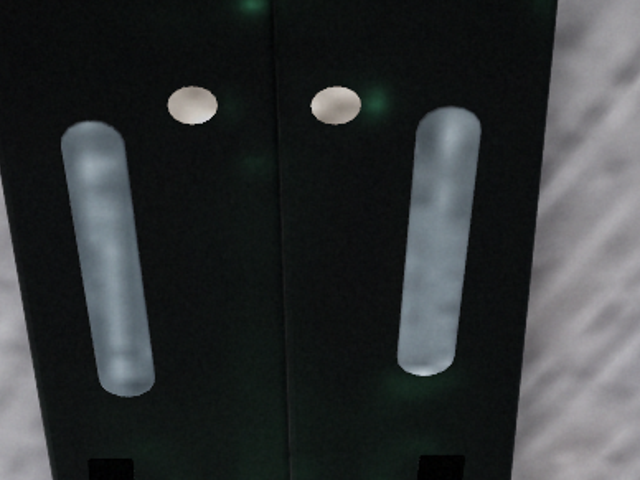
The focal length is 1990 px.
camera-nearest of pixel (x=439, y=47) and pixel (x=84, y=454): pixel (x=439, y=47)
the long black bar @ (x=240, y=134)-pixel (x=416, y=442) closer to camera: long black bar @ (x=240, y=134)
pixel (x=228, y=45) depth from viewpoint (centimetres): 21.1
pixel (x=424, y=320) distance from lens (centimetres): 24.2
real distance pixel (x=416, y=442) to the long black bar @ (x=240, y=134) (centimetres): 5.9
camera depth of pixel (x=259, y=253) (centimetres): 23.3
